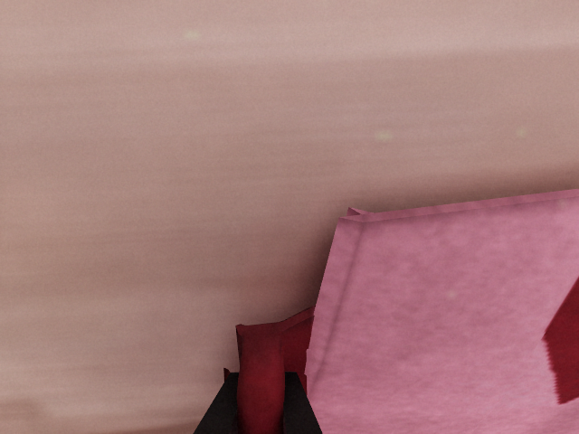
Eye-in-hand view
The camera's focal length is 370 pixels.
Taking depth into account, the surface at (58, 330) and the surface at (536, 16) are 0.170 meters apart.
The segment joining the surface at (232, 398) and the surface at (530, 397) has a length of 0.114 meters.
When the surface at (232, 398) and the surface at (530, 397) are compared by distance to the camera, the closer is the surface at (232, 398).
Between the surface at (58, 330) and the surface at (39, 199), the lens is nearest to the surface at (39, 199).
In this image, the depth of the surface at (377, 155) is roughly 0.104 meters.
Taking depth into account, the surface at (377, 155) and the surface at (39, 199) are 0.096 meters apart.
